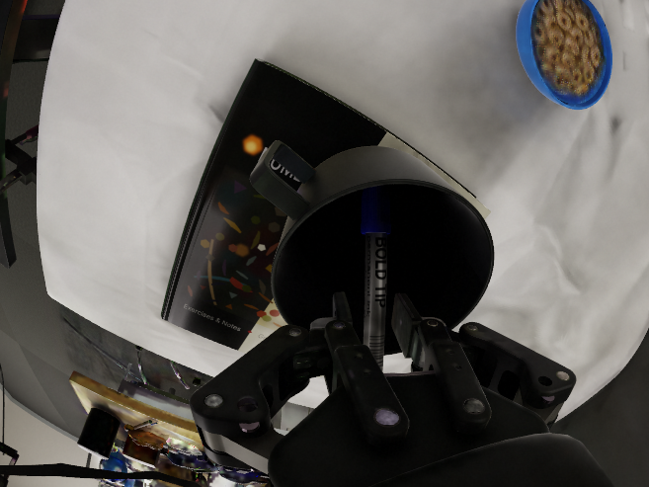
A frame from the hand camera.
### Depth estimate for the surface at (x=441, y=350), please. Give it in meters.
Its depth is about 0.093 meters.

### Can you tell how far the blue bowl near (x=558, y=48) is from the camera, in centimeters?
Its depth is about 13.4 centimeters.

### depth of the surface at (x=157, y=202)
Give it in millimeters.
242 millimeters.

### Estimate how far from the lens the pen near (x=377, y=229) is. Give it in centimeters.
Its depth is about 17.8 centimeters.

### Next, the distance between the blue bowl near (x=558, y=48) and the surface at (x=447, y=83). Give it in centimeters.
The distance is about 9.8 centimeters.

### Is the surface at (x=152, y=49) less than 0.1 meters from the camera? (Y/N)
N.

